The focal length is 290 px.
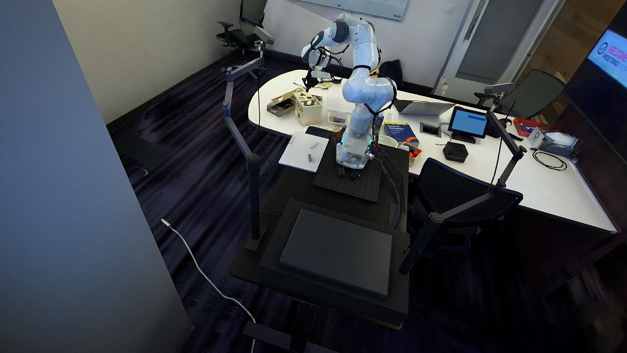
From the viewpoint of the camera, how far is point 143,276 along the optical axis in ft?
3.371

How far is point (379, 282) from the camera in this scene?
2.933ft

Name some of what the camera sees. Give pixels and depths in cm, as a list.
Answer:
- wooden shape sorter box (306, 116): 193.8 cm
- black box (458, 154): 183.7 cm
- silver laptop (426, 108): 217.6 cm
- black tablet (474, 122): 204.1 cm
- white rectangular slab (308, 153): 149.9 cm

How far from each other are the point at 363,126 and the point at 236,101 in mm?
2666

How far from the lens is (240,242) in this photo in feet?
6.893

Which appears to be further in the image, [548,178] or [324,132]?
[548,178]

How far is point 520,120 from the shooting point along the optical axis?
2.400 meters

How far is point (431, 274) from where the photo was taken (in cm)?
208.8

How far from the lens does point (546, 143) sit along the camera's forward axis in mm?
2073

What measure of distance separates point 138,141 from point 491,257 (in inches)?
131.01

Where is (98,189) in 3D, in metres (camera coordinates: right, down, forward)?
(-0.559, 0.033, 0.744)

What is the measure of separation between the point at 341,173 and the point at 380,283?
0.599 metres

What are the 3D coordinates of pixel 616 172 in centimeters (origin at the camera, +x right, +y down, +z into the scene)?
(177.2, -2.3, 167.3)

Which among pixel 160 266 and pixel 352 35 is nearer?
pixel 160 266

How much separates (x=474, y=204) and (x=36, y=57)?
3.575 feet

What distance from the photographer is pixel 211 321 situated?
1.680 meters

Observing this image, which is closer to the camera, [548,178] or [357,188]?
[357,188]

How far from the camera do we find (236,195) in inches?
95.83
